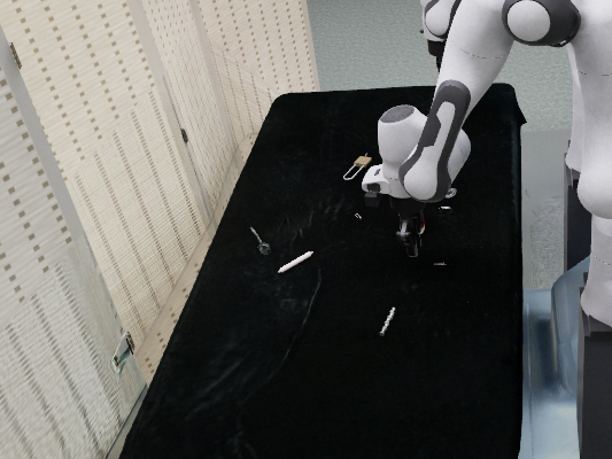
distance from camera to the point at column 60, row 432?
[A] 167 centimetres
[B] 114 centimetres
[C] 243 centimetres
Answer:
A
distance from camera to the point at column 136, row 9?
[A] 387 centimetres
[B] 61 centimetres
[C] 210 centimetres
[D] 113 centimetres
Answer:
C
distance camera the point at column 417, row 428
[A] 155 centimetres
[B] 313 centimetres
Answer:
A
How far apart, point to point, are the point at column 528, row 41 and the point at column 441, row 247?
[A] 15 centimetres
[B] 32 centimetres
[C] 150 centimetres
[D] 70 centimetres
Answer:
D
Distance of the point at column 441, row 247 from the lens?
[A] 107 centimetres
[B] 33 centimetres
[C] 59 centimetres
[D] 194 centimetres
Answer:
D
